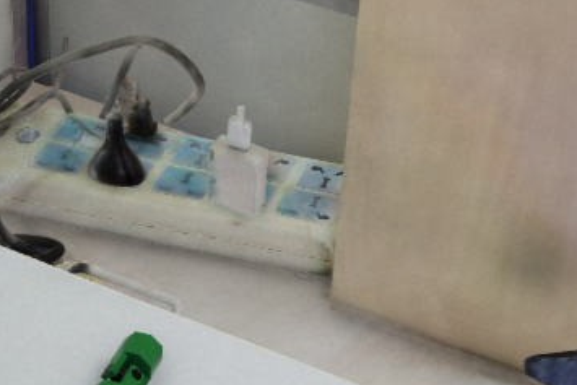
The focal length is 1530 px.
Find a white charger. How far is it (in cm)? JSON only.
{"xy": [238, 186], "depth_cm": 94.4}
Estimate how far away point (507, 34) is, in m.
0.800
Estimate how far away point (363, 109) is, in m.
0.857
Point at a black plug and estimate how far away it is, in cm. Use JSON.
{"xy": [117, 164], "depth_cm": 96.0}
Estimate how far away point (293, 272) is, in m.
0.969
